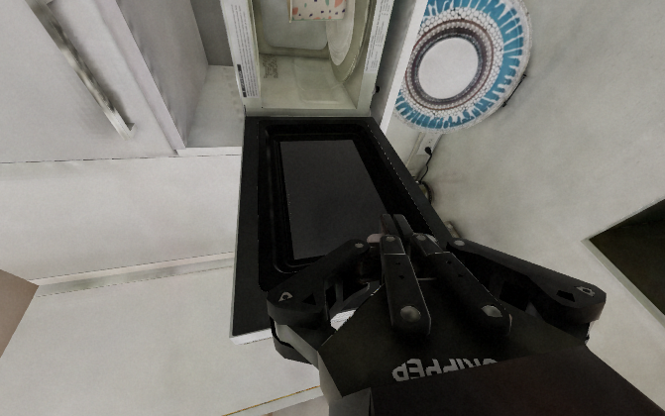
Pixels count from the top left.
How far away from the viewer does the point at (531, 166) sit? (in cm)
65.1 cm

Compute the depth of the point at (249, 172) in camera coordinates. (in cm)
33.8 cm

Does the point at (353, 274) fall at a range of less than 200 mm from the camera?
Yes

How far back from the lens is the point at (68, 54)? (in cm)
29.1 cm

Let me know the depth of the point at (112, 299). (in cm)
68.3 cm

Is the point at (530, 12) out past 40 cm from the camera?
Yes

